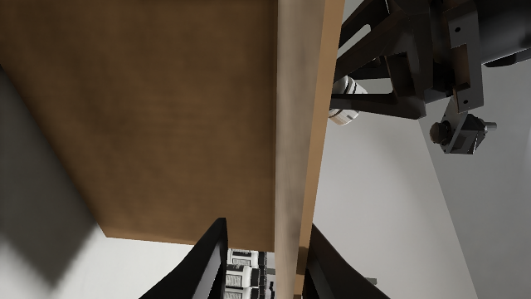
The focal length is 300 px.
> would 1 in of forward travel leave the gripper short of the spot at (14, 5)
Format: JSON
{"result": true}
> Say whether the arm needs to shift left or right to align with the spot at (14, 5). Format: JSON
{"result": "left"}
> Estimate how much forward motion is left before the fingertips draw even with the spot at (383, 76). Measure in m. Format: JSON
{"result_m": 0.16}
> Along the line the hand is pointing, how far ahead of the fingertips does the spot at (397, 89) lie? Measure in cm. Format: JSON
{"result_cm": 10}
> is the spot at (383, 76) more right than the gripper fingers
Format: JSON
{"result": true}
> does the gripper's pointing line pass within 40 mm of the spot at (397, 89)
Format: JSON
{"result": false}
